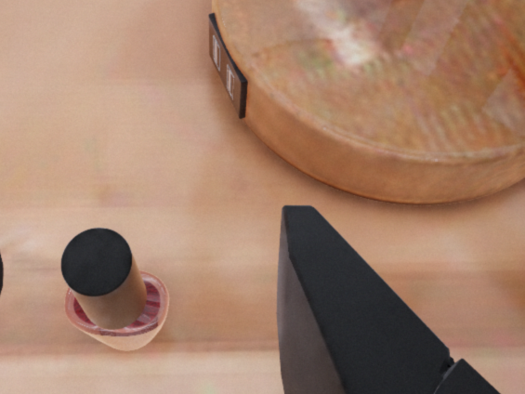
Do we move right or left to line up with point (510, 352)?
right

How far is point (510, 352) in front of your fingers, counting only the gripper's forward direction in centimetres?
6.8 cm

Operator here: in the gripper camera, should I jog up or down to aim at point (510, 352)?
down

